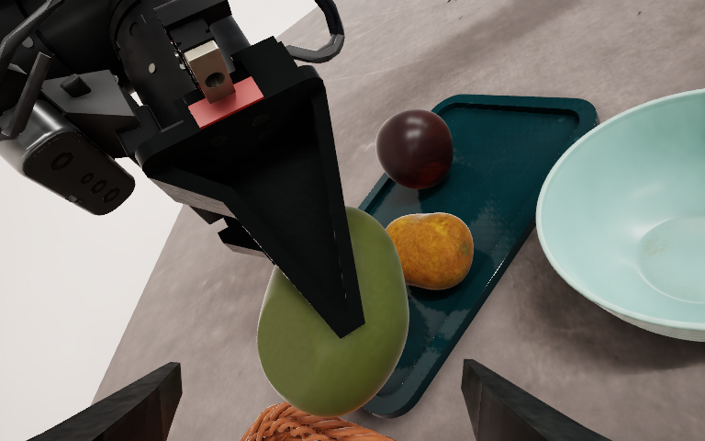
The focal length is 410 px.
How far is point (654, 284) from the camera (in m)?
0.212
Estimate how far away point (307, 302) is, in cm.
14.7
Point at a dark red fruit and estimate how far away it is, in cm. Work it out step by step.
Pixel: (408, 143)
Edge pixels: (414, 109), (414, 189)
Size in pixels = 189 − 109 = 80 px
Physical size ≈ 6.3 cm
Distance = focal length × physical size ÷ size in pixels = 410 × 6.3 ÷ 80 = 32.3 cm
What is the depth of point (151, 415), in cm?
9.8
